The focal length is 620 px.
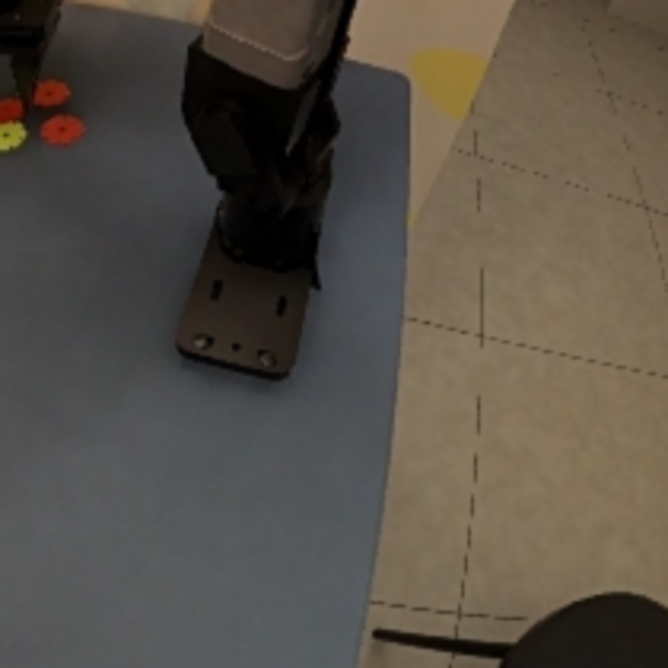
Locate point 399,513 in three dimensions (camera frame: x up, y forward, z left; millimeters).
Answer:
(-335, 1120, -127)

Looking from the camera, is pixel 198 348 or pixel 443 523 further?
pixel 443 523

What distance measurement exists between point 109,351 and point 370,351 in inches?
6.21

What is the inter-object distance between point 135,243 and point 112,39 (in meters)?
0.241

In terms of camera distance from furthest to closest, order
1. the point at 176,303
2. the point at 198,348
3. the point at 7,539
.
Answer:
1. the point at 176,303
2. the point at 198,348
3. the point at 7,539

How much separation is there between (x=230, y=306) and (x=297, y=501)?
120mm

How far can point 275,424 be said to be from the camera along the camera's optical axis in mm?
347

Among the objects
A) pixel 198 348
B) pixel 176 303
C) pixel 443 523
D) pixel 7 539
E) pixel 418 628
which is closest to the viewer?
pixel 7 539

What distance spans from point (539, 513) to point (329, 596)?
994mm

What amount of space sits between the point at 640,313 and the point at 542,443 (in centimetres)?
52.5

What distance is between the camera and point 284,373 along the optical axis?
35.0cm

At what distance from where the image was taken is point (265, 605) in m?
0.296

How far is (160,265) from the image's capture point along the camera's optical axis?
0.380m

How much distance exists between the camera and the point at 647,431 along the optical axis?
1336 millimetres

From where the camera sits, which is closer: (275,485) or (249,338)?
(275,485)

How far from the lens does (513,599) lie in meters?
1.079

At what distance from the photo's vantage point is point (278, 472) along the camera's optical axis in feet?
1.094

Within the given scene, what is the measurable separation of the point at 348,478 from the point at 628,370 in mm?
1287

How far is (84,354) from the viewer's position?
0.337 m

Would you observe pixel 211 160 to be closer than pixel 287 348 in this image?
Yes

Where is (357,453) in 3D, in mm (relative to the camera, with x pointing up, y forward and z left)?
(-68, 350, -15)

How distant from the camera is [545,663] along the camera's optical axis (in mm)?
575

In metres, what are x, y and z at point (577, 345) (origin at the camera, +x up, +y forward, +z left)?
(-0.047, 1.416, -0.583)
